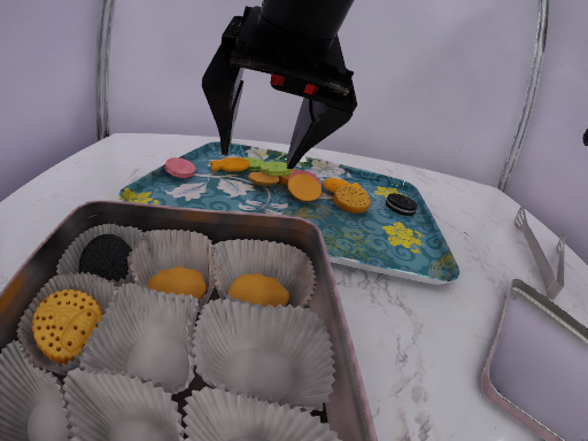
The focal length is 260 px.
Q: Determine the additional camera distance of the orange cookie located at (x=304, y=190) over the paper cup located at (x=138, y=317). Answer in centimeters.
A: Roughly 18.8 cm.
Q: Which object, pixel (x=364, y=334) or pixel (x=122, y=385), has more distance to the camera?
A: Pixel (x=364, y=334) is the more distant one.
Q: depth check: pixel (x=120, y=261) vs the black cookie located at (x=409, y=208), which is farther
A: That's the black cookie located at (x=409, y=208).
Q: How far is it from the paper cup located at (x=138, y=317) over to the black cookie located at (x=409, y=208)? Answer in centimeters.
A: It comes to 33.0 cm.
Q: Checking: how far is pixel (x=202, y=163) from my camera right now? Answer in centimeters.
A: About 39.3 cm.
